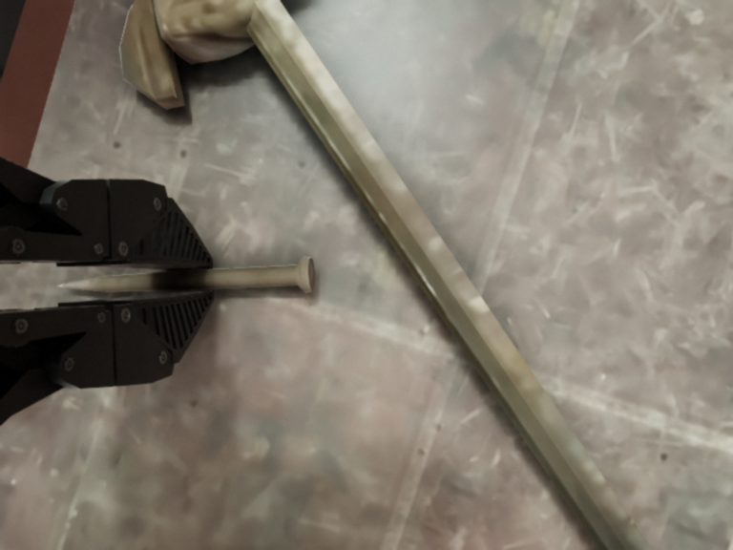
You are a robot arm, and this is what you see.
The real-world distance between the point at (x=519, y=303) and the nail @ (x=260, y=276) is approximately 12 cm.
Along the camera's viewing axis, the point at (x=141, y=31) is 18 cm out.
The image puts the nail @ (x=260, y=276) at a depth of 19 cm.
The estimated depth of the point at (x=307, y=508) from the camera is 20 cm.
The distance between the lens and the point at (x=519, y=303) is 20 cm.
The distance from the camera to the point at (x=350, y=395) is 20 cm.
